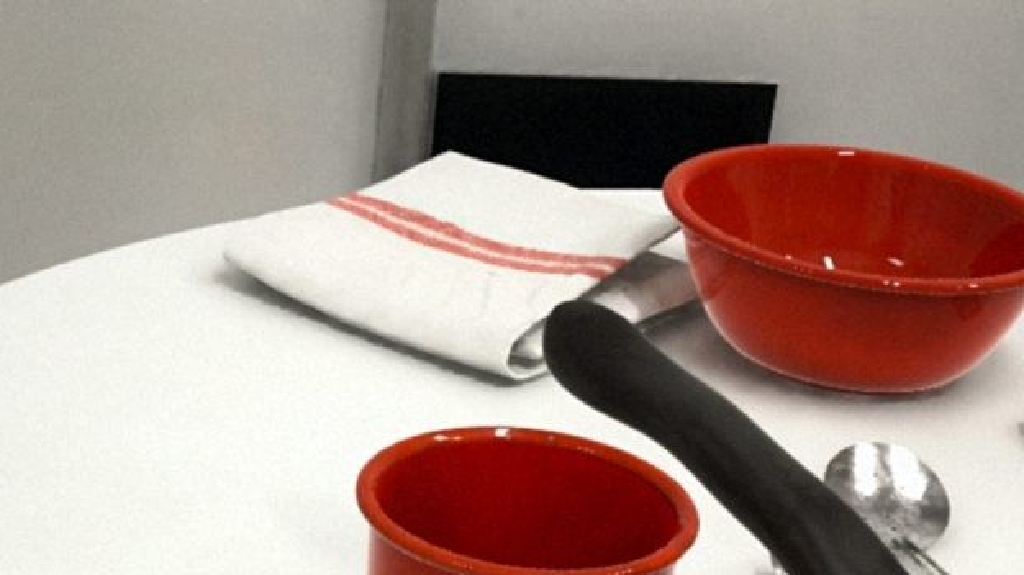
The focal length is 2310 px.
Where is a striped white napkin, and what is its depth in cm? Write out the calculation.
Pixel: (485, 244)
Edge pixels: (290, 208), (668, 319)
Size in pixels = √((668 − 290)² + (319 − 208)²) = 394 px
True size ≈ 16.7 cm
Depth = focal length × true size / size in pixels = 2310 × 16.7 / 394 = 97.9 cm
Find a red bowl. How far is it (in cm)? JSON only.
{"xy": [913, 297], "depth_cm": 87.1}
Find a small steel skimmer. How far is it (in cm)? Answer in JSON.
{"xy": [890, 459], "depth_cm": 81.6}
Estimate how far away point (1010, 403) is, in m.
0.93
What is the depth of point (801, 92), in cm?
135.7
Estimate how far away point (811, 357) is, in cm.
90.1
